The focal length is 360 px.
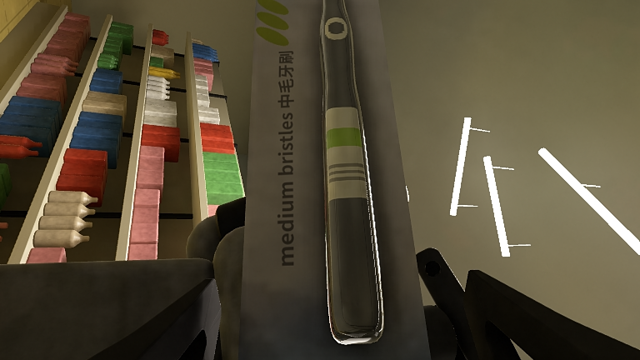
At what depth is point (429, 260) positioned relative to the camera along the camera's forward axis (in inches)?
16.11

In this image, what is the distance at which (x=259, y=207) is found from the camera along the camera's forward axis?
0.122 metres

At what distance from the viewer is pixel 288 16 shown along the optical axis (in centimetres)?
15.8

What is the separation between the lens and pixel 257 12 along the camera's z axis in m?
0.160

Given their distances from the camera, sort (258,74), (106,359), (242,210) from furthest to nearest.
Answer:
(242,210) > (258,74) > (106,359)

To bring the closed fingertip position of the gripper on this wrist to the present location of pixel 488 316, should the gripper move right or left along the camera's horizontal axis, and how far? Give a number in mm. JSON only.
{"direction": "right", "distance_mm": 38}

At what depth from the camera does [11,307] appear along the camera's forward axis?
22.6 centimetres

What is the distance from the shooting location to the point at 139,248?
1850 mm

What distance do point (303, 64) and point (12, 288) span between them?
243 millimetres

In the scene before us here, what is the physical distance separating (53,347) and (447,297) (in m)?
0.337

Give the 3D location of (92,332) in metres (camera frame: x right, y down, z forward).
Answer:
(-0.146, 0.098, 0.230)

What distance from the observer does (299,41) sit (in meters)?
0.152

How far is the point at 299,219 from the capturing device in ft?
0.394

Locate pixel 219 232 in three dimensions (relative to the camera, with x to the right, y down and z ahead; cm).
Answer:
(-10.4, 5.4, 37.3)

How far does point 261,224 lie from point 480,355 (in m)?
0.076

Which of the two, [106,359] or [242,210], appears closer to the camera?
[106,359]

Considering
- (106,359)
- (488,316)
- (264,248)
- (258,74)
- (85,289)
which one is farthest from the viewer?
(85,289)

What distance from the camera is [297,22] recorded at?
15.7cm

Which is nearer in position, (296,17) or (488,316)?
(488,316)

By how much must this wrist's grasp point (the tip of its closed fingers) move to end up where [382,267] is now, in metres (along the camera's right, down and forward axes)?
(0.013, -0.007, 0.001)

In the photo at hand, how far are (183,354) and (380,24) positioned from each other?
0.142 metres

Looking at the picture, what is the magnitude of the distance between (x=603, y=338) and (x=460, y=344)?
1.068 ft

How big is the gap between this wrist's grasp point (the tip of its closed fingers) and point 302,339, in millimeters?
19

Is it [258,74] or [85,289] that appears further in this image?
[85,289]

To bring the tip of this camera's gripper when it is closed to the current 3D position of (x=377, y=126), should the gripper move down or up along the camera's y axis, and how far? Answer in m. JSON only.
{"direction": "up", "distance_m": 0.054}

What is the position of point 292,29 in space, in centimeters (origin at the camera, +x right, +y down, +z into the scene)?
(-1.2, -6.5, 15.5)

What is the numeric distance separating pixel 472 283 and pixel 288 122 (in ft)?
0.271
